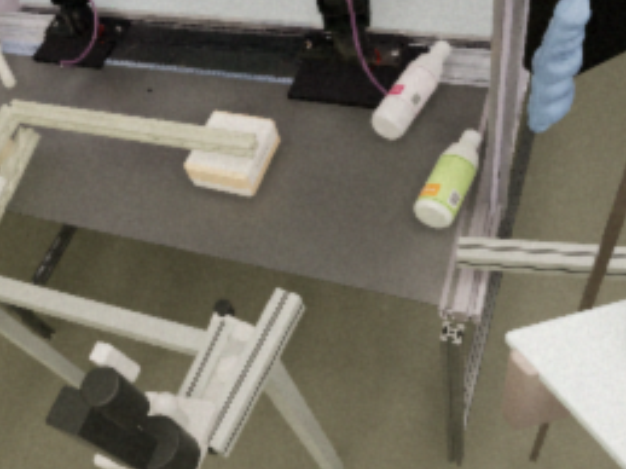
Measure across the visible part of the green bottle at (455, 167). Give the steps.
Physical span ≈ 17.0 cm
Edges: (428, 224), (474, 130)
Span in the image = sqrt((474 - 428)^2 + (224 - 130)^2) = 105 px
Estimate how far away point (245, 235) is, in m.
1.097
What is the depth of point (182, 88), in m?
1.317
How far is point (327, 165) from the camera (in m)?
1.135
